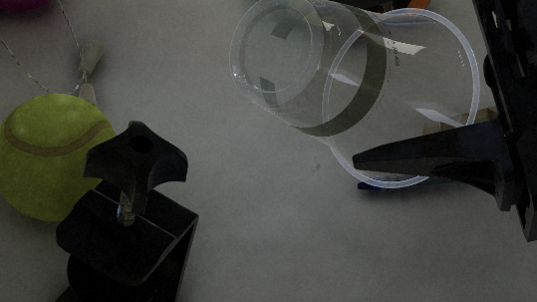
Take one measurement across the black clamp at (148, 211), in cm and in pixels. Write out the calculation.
True size ≈ 5.4 cm
Edges: (71, 211), (191, 211)
Size in the image = 191 − 71 = 120 px
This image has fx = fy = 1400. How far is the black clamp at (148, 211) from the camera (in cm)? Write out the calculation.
Distance from the camera = focal length × true size ÷ size in the image = 1400 × 5.4 ÷ 120 = 63.0 cm
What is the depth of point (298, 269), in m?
0.717
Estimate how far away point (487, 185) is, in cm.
68.0
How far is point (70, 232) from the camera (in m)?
0.612
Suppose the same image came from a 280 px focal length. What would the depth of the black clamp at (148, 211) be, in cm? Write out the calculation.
Distance from the camera = focal length × true size ÷ size in the image = 280 × 5.4 ÷ 120 = 12.6 cm
